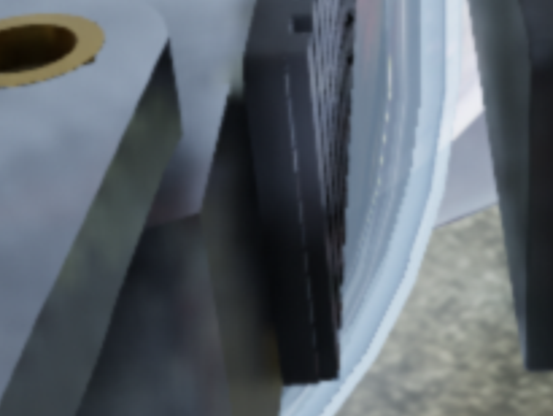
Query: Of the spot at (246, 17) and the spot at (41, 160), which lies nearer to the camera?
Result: the spot at (41, 160)
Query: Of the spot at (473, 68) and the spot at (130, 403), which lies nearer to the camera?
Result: the spot at (130, 403)
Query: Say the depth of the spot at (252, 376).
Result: around 2.1 inches
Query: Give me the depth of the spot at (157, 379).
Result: around 1.8 inches
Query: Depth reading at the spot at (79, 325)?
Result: around 1.3 inches
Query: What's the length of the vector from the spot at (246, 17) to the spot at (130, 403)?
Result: around 0.8 inches
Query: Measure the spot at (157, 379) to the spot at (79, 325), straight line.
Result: around 0.5 inches
